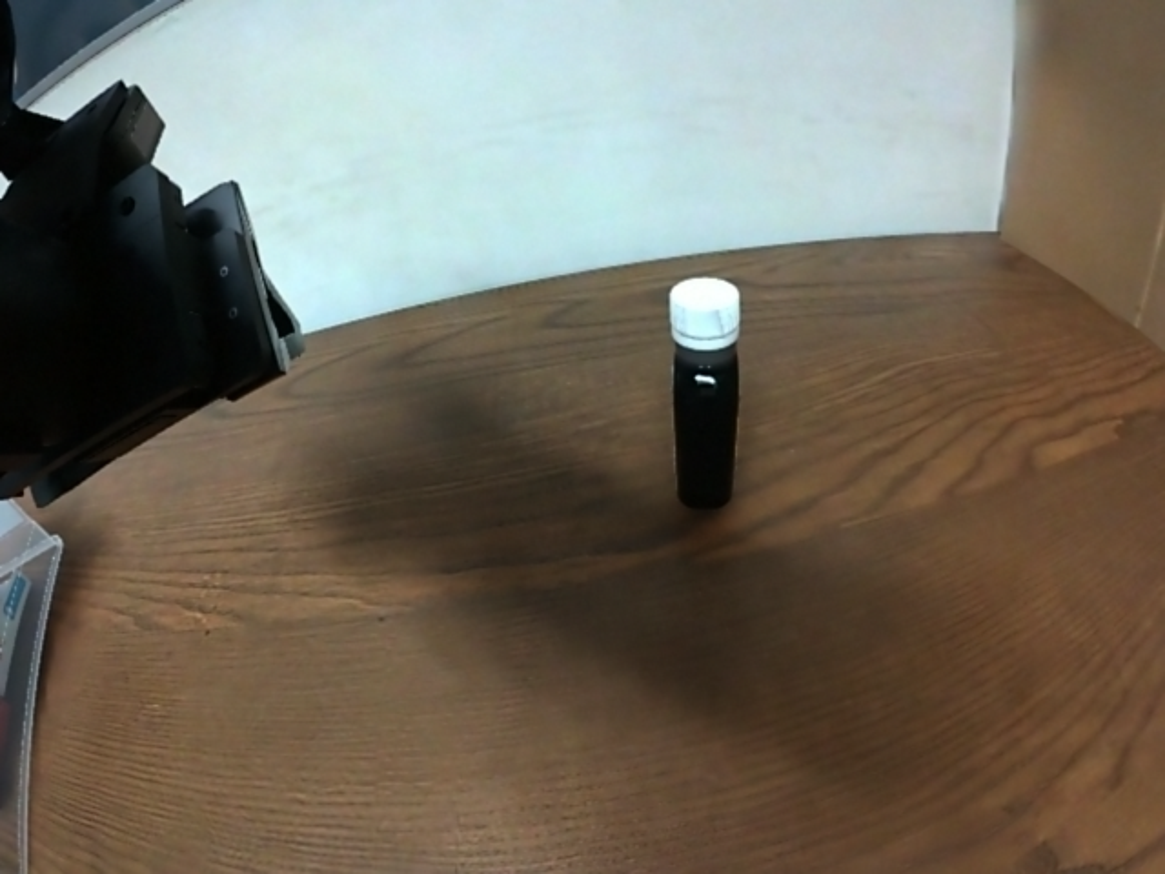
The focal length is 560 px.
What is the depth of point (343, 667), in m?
0.24
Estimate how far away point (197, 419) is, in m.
0.44
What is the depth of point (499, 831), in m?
0.17
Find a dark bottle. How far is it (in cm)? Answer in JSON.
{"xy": [696, 439], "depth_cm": 24.7}
